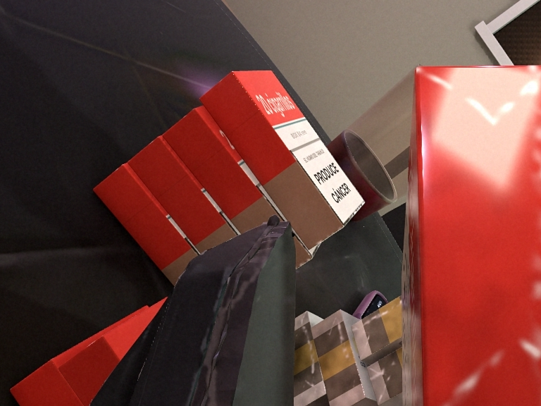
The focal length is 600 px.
[INFO] gap fingertips the pack at 346,365: 235 millimeters.
[INFO] sideways alignment to point 201,244: Left: 97 millimeters.
[INFO] side offset from the jaws to point 110,81: Left: 174 millimeters.
[INFO] point 50,300 horizontal side vs hand: Left.
